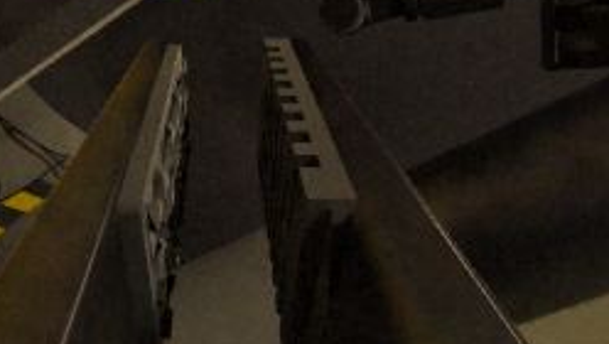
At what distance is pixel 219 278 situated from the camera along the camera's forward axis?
416mm

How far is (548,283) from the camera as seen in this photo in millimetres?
373

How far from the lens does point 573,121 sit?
15.13 inches

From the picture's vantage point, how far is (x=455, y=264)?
0.030 m

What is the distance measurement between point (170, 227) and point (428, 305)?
3.0cm

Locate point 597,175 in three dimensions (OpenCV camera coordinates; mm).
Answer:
(207, -3, 360)

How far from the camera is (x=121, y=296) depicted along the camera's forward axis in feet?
0.109

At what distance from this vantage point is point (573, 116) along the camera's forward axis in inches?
15.27

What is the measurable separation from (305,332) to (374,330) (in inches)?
0.59

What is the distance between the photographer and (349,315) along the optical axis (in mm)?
37

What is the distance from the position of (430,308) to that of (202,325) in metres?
0.412

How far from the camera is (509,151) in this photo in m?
0.390

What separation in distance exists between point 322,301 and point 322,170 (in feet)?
0.037

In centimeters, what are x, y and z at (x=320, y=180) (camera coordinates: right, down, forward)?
(0.1, 0.0, 3.5)

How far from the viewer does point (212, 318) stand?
398 millimetres

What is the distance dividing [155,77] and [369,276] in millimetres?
35

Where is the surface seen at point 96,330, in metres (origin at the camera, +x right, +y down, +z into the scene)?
(-0.015, 0.011, 0.027)
